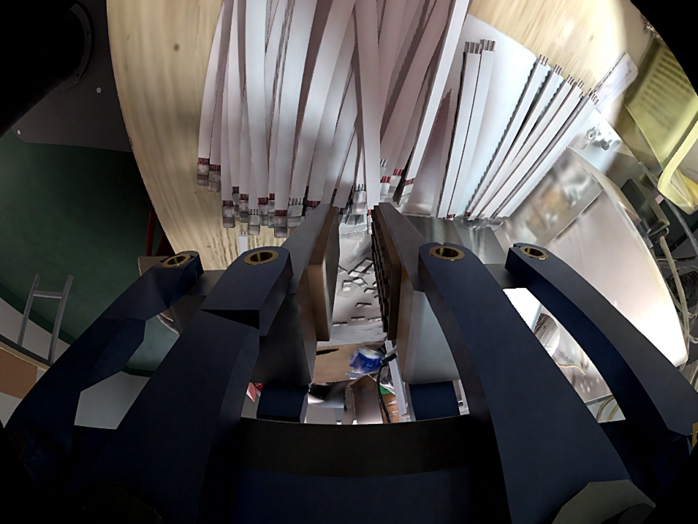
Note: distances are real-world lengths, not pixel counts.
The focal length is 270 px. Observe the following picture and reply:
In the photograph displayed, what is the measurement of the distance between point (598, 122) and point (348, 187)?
0.16m

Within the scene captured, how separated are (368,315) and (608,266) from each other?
23.1 centimetres

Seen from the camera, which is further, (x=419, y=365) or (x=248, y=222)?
(x=248, y=222)

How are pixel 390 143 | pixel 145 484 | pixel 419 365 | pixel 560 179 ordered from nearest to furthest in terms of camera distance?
pixel 145 484 < pixel 419 365 < pixel 390 143 < pixel 560 179

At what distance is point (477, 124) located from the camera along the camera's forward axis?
0.10 metres

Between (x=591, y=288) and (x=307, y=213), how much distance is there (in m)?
0.11

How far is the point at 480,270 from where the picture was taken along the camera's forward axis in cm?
3.6

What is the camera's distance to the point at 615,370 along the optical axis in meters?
0.02

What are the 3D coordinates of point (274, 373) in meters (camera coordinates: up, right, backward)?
(-0.022, -0.015, -0.048)

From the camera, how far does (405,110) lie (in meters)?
0.09

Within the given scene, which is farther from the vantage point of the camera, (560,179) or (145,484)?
(560,179)

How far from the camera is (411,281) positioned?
0.141 ft

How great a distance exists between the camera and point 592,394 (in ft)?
0.28

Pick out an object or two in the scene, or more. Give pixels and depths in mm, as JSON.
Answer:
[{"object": "white flat cable", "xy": [484, 72], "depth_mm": 79}]

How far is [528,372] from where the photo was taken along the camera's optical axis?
18 mm

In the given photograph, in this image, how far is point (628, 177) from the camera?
13.4 centimetres

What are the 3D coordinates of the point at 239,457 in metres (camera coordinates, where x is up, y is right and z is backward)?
(-0.016, -0.009, -0.017)

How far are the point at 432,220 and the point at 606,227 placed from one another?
105mm
